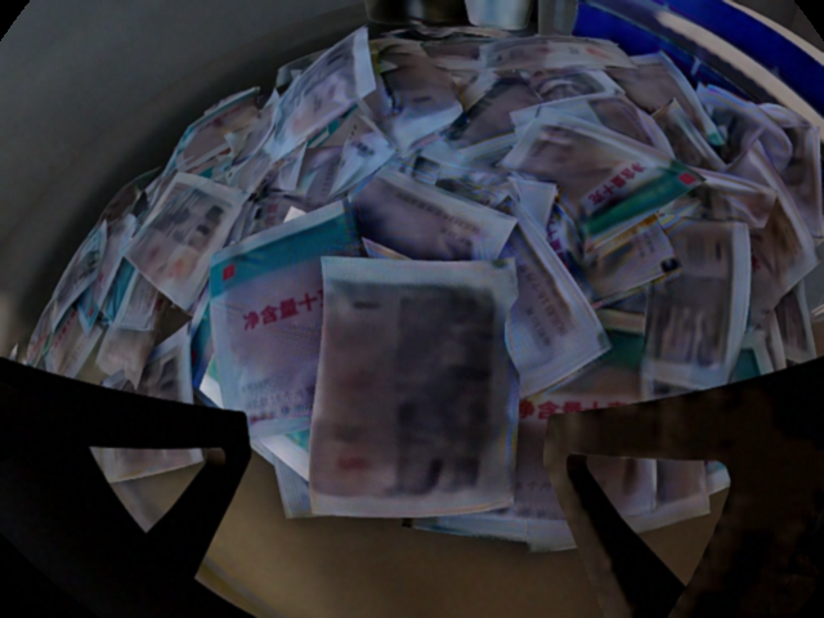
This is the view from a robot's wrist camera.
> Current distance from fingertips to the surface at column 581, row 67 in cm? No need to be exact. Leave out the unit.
22
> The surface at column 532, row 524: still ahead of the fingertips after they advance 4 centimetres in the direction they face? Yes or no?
No
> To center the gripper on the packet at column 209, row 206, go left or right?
left
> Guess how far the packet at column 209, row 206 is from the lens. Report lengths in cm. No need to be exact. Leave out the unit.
19
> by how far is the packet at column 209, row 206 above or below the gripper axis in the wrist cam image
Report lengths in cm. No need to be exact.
up 10
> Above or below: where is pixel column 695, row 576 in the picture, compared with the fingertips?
Below
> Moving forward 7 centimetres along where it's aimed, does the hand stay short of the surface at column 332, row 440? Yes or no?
No
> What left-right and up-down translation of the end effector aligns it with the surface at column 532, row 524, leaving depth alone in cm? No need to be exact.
right 5; down 5
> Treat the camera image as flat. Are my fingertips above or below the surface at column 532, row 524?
Above
